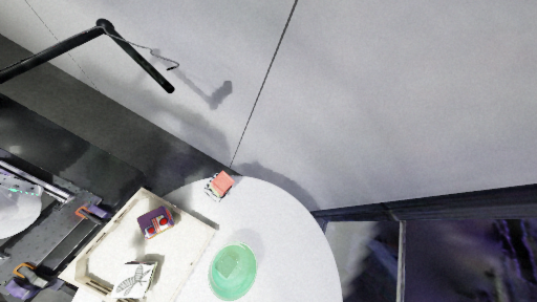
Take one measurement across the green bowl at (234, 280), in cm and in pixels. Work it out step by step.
True span ≈ 15.4 cm
Opposite edges: (207, 271), (256, 271)
Apparent span = 256 - 207 = 49 px
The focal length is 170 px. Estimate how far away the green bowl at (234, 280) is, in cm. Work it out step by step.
Distance = focal length · true span / apparent span = 170 · 15.4 / 49 = 53.4 cm
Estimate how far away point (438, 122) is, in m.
0.55
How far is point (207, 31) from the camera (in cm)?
65.8
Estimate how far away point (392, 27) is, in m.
0.42
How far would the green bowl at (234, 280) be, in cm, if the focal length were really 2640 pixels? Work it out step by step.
Distance = focal length · true span / apparent span = 2640 · 15.4 / 49 = 829.7 cm
